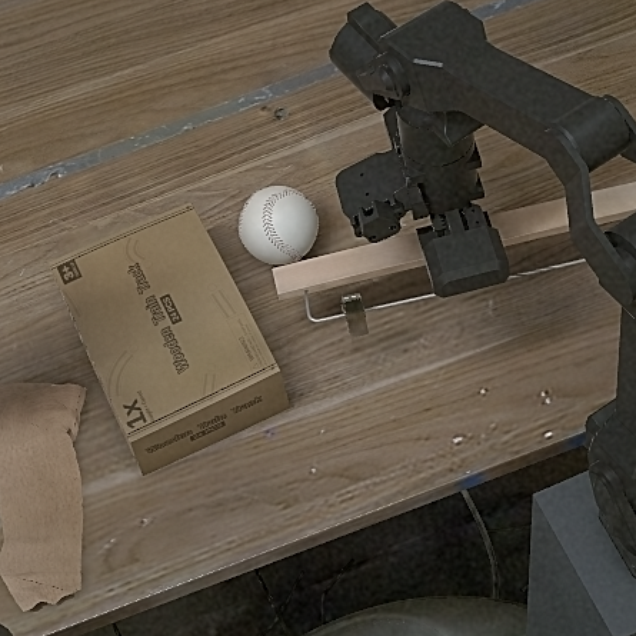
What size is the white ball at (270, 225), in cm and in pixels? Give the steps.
Actual span ≈ 7.3 cm
Opposite edges: (238, 225), (318, 225)
Apparent span = 318 - 238 = 80 px
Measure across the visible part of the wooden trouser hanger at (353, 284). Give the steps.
Actual span ≈ 7.7 cm
Opposite edges: (345, 250), (366, 334)
Apparent span = √((366 - 345)² + (334 - 250)²) = 87 px
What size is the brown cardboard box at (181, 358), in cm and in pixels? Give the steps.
Actual span ≈ 21.5 cm
Opposite edges: (122, 229), (219, 441)
Apparent span = √((219 - 122)² + (441 - 229)²) = 233 px
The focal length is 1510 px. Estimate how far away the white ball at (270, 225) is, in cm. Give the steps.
Distance = focal length × actual span / apparent span = 1510 × 7.3 / 80 = 137.8 cm
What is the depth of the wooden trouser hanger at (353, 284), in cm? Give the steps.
Distance = focal length × actual span / apparent span = 1510 × 7.7 / 87 = 133.6 cm
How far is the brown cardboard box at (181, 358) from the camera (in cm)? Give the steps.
Distance = focal length × actual span / apparent span = 1510 × 21.5 / 233 = 139.3 cm
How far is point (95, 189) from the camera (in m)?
1.49
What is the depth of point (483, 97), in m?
1.01
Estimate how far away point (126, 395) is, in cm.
127.7
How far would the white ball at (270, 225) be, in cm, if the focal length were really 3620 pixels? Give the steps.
Distance = focal length × actual span / apparent span = 3620 × 7.3 / 80 = 330.3 cm
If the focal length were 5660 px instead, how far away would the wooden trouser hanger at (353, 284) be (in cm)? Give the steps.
Distance = focal length × actual span / apparent span = 5660 × 7.7 / 87 = 500.9 cm
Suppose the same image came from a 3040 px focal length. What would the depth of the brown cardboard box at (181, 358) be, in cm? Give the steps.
Distance = focal length × actual span / apparent span = 3040 × 21.5 / 233 = 280.5 cm
